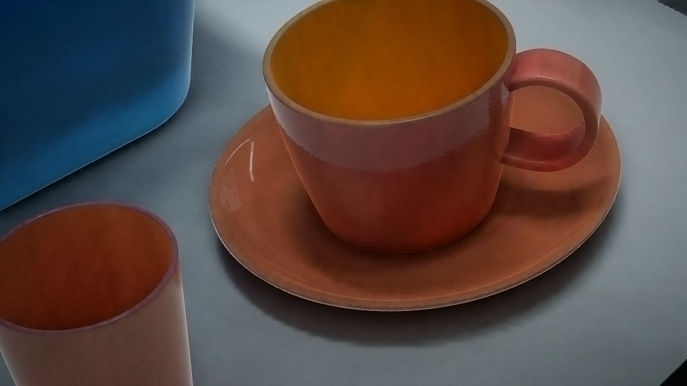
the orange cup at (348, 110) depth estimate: 461 mm
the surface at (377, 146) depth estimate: 409 mm
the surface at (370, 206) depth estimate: 423 mm
